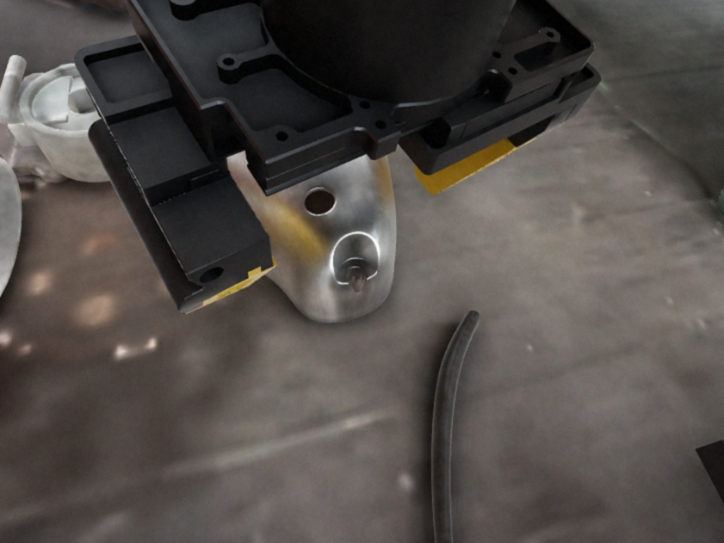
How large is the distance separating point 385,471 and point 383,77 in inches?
5.01

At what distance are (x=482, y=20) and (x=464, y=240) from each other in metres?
0.14

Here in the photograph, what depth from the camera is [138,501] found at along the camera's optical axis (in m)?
0.15

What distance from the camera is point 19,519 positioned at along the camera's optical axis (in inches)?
5.90

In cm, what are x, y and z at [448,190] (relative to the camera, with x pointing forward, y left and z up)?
(23.3, -4.3, 4.1)

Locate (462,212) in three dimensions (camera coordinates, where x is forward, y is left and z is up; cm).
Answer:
(22.6, -4.9, 2.9)

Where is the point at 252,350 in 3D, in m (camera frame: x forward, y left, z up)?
(0.182, 0.041, -0.030)

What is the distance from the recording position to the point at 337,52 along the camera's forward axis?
9.2cm

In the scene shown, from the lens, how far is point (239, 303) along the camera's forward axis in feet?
0.63

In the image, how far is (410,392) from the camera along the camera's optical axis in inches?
7.01

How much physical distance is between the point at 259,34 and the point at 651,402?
0.616 ft

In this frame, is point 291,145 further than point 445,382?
No

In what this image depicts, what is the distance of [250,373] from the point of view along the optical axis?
0.583 feet

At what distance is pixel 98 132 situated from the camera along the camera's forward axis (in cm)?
13.0

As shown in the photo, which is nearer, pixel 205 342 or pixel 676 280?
pixel 205 342

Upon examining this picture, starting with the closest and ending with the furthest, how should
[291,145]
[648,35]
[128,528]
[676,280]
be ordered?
[291,145]
[128,528]
[676,280]
[648,35]

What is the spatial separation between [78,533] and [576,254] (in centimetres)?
21.6

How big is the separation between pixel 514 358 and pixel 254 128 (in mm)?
138

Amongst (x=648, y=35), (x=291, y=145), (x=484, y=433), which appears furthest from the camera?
(x=648, y=35)

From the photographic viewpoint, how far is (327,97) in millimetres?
103

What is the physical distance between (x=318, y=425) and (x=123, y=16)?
275mm

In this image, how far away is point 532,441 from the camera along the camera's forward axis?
6.76 inches

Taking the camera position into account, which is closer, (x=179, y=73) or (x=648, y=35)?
(x=179, y=73)
